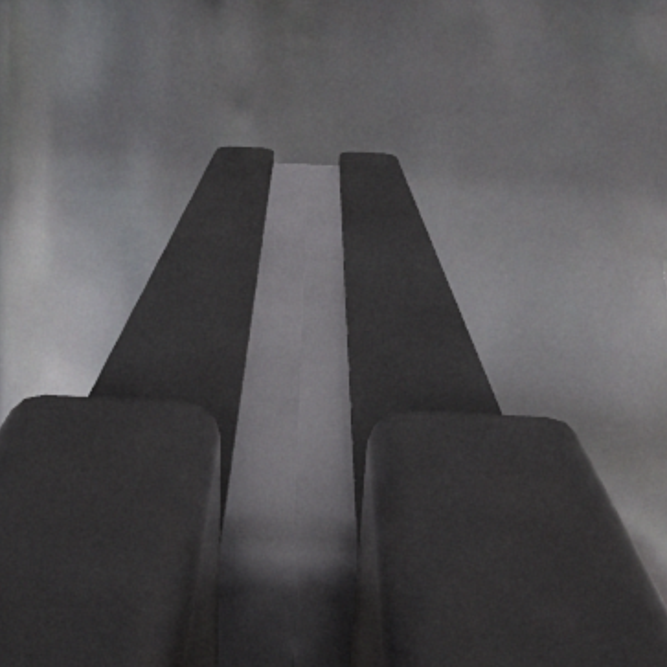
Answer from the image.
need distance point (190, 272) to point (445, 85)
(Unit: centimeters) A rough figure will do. 11 cm
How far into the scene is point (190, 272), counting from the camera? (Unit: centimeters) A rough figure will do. 6 cm
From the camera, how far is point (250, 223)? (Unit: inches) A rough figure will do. 3 in
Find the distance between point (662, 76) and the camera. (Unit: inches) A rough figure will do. 7 in
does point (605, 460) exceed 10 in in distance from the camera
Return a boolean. False
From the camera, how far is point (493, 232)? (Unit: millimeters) 168 mm
